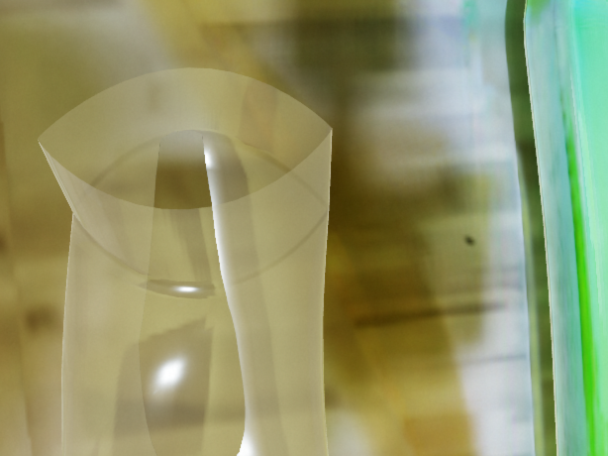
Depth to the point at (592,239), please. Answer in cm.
28.1 cm
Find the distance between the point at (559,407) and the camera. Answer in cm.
30.3 cm
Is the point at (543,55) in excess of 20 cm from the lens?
yes
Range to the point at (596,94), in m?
0.282 m
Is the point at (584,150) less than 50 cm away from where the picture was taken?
yes
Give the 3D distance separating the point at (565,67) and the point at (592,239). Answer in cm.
5.5 cm
